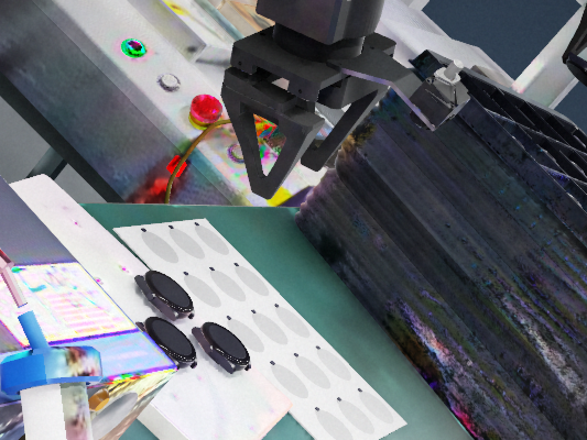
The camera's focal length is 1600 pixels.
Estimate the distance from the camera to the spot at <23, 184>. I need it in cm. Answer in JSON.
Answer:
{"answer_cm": 106.2}
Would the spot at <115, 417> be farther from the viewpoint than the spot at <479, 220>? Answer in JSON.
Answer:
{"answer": false}
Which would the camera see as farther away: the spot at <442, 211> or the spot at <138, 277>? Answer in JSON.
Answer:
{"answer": "spot at <442, 211>"}
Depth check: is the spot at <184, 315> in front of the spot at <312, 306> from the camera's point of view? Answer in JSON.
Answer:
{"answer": true}
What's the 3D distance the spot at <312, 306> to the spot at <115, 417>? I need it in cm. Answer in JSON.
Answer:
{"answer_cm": 48.1}
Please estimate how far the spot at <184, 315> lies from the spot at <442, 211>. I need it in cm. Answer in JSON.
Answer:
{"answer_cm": 37.1}
